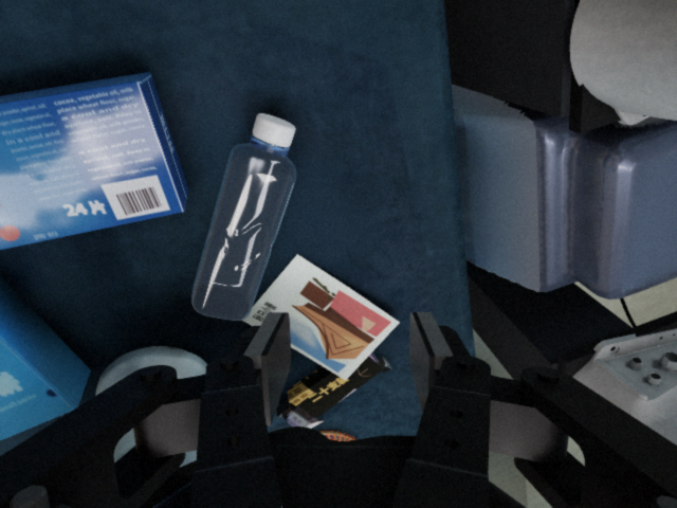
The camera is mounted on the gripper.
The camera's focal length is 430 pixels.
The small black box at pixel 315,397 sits 51.4 cm from the camera.
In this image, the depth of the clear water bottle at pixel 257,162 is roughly 33.3 cm.
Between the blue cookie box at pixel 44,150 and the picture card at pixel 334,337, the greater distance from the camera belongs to the picture card.
